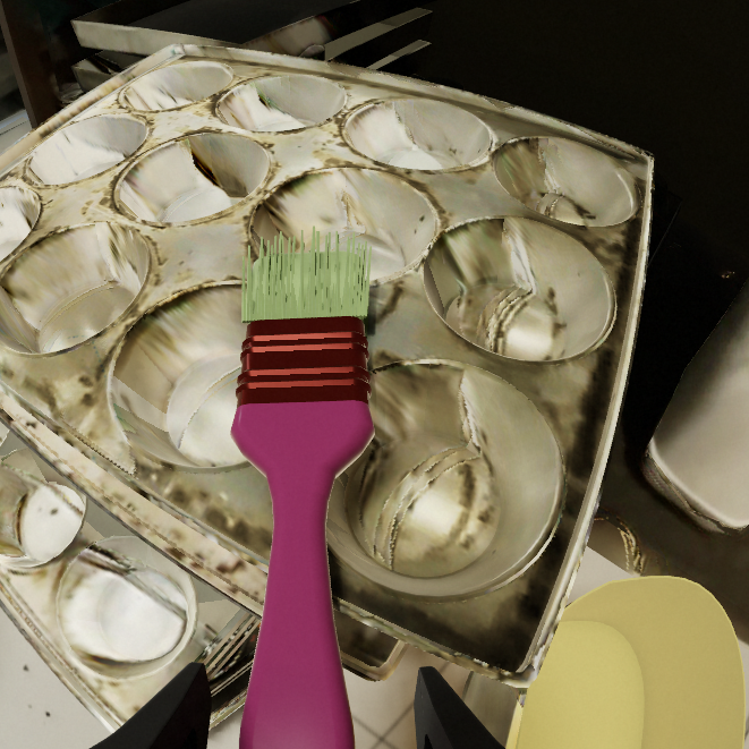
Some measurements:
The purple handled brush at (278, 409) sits 72 millimetres from the gripper's fingertips.
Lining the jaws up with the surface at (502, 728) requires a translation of 84 millimetres to the right and 130 millimetres down.
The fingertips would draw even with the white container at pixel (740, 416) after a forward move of 192 millimetres.
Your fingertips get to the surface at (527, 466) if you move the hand 65 millimetres to the right, 20 millimetres up and 66 millimetres forward.
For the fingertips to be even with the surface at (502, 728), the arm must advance 73 millimetres.
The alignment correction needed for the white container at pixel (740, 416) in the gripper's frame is 280 millimetres to the right and 24 millimetres down.
